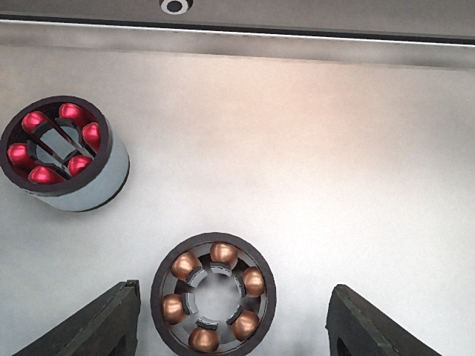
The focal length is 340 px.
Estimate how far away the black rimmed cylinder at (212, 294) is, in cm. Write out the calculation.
Real size ≈ 3.5 cm
Edges: (150, 294), (275, 294)
Size in the image = 275 − 150 = 125 px
Depth = focal length × real size ÷ size in the image = 340 × 3.5 ÷ 125 = 9.5 cm
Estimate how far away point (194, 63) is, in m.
0.15
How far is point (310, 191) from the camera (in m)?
0.13
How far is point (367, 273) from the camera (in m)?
0.12
